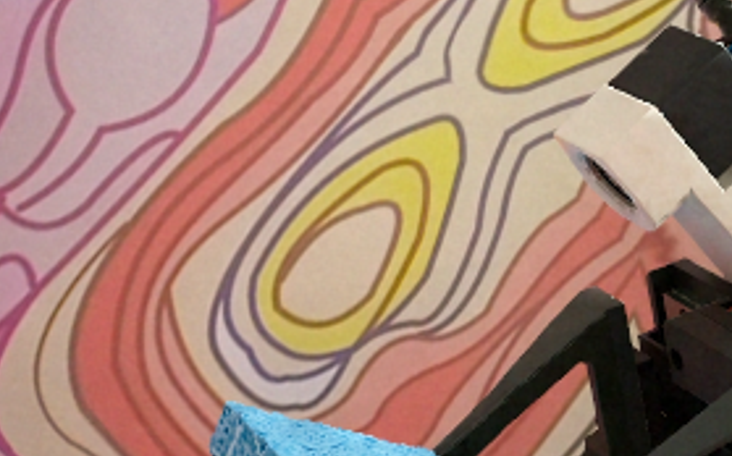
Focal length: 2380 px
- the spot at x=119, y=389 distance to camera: 128 cm
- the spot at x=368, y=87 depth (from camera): 128 cm
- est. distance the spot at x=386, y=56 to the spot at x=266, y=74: 7 cm
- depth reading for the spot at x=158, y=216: 126 cm
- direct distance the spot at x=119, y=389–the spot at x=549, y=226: 26 cm
